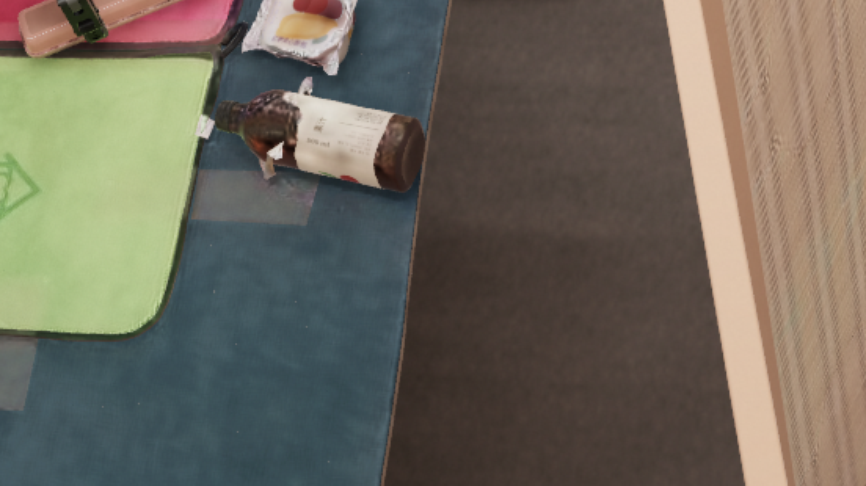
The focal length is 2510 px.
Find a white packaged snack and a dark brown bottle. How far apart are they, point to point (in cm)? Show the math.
White packaged snack: at (289, 14), depth: about 230.1 cm
Dark brown bottle: at (394, 143), depth: about 215.6 cm
Difference across the image: about 14.8 cm
Depth difference = 230.1 - 215.6 = 14.5 cm
Distance = sqrt(difference across the image^2 + depth difference^2) = sqrt(14.8^2 + 14.5^2) = 20.7 cm
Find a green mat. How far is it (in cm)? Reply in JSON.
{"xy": [98, 141], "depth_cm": 230.0}
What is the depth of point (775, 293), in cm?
184.2
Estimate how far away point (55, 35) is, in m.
2.345
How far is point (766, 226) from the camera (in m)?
1.759
